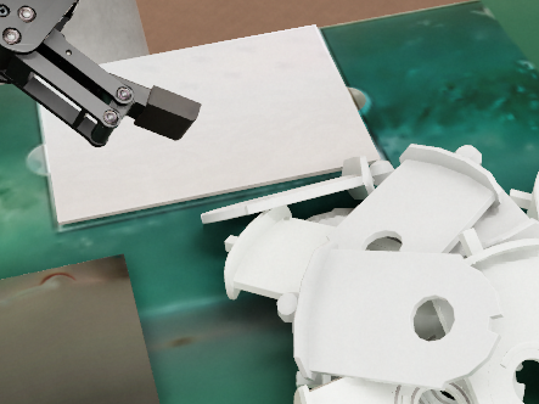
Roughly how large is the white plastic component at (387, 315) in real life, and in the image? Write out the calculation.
True size ≈ 9.3 cm
Endpoints: (277, 307), (491, 323)
Size in the image = √((491 - 277)² + (323 - 307)²) = 215 px
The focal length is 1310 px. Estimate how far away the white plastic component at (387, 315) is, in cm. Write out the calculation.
Depth = focal length · true size / size in the image = 1310 · 9.3 / 215 = 56.7 cm
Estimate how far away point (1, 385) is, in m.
0.583
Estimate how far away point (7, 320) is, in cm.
61.6
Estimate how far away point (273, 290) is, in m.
0.589
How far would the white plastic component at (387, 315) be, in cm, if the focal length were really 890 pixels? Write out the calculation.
Depth = focal length · true size / size in the image = 890 · 9.3 / 215 = 38.5 cm
